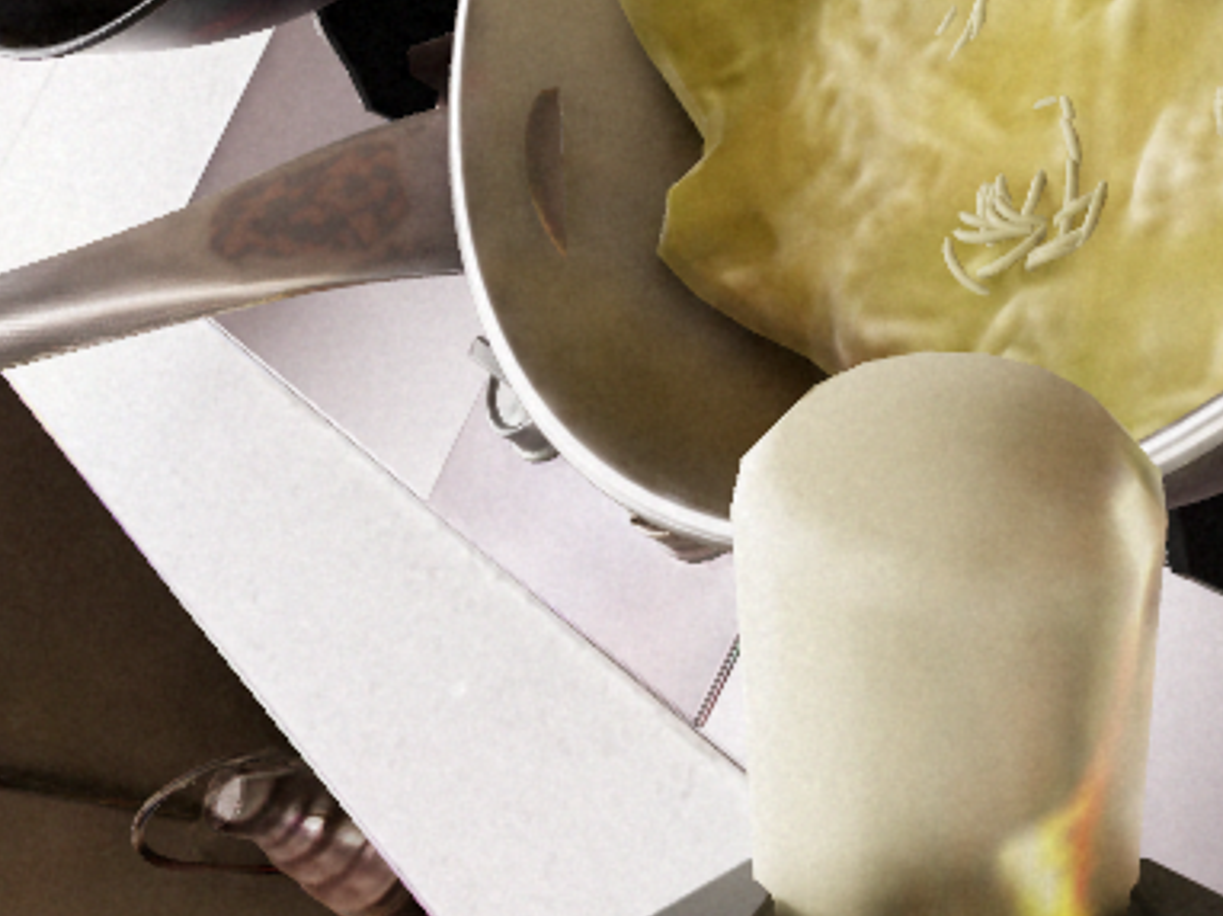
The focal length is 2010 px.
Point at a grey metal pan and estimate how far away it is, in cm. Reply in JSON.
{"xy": [725, 43], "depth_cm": 46.8}
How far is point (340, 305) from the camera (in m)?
0.761
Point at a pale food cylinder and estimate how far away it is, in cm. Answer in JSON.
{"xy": [968, 565], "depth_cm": 9.1}
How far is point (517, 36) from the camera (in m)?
0.457
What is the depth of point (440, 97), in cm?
74.2
